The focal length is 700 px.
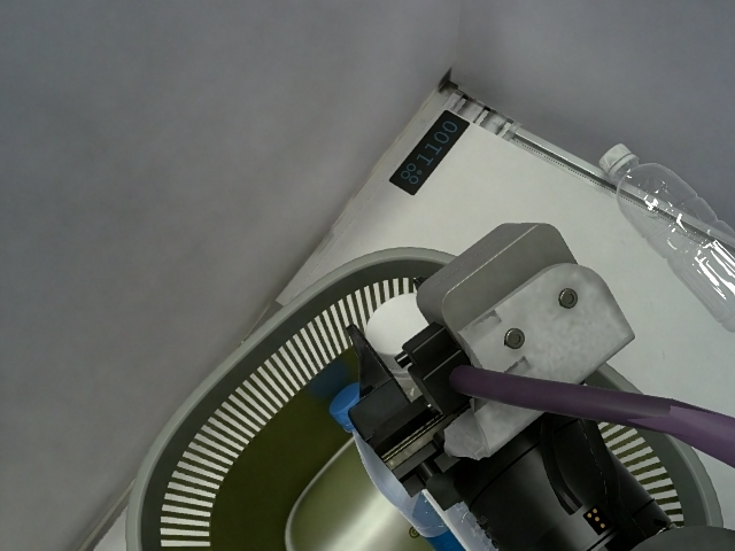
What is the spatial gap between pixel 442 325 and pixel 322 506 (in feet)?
1.586

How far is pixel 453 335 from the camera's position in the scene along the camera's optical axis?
19.3 cm

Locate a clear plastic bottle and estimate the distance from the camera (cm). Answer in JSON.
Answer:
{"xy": [647, 201], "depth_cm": 66.8}

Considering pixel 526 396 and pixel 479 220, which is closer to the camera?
pixel 526 396

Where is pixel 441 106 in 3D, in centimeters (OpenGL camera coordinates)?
(8.4, 19.1, -78.9)

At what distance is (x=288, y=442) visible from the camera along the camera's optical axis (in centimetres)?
52.7

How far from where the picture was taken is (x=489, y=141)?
2.520ft

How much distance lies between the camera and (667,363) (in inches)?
26.22

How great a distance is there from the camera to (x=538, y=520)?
9.44 inches

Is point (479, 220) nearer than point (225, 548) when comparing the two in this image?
No

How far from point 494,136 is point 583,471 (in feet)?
1.889

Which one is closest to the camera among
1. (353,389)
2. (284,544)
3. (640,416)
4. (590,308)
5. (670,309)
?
(640,416)

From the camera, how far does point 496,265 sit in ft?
0.633

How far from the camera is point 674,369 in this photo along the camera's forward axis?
66.4 cm

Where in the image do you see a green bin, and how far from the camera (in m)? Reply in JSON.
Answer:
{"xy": [268, 489], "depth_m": 0.549}

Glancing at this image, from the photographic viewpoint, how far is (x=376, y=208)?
2.450ft

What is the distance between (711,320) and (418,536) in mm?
350

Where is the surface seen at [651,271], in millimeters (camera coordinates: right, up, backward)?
(285, 4, -701)

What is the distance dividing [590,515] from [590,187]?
0.559 m
